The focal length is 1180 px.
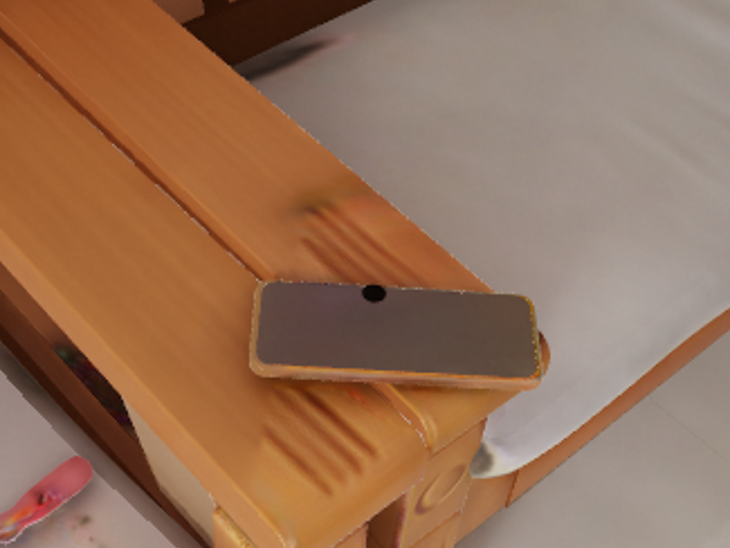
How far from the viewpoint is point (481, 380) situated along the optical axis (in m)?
0.74

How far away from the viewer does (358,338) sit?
29.82 inches

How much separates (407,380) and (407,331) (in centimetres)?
3.7

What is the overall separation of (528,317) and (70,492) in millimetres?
356

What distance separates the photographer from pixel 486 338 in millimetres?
766

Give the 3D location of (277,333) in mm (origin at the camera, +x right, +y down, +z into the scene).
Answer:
(-56, 38, 755)

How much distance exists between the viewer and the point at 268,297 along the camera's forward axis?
775mm

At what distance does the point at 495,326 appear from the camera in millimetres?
773

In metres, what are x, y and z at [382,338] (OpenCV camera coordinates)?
(0.012, 0.041, 0.759)

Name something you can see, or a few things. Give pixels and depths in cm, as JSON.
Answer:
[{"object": "screwdriver", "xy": [50, 497], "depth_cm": 84.9}, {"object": "grey smartphone", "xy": [293, 322], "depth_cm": 76.2}]

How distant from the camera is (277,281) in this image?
2.575 feet

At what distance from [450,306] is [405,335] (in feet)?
0.13

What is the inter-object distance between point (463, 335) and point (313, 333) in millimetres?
98

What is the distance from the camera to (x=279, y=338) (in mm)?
752

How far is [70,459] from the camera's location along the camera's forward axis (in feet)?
2.85
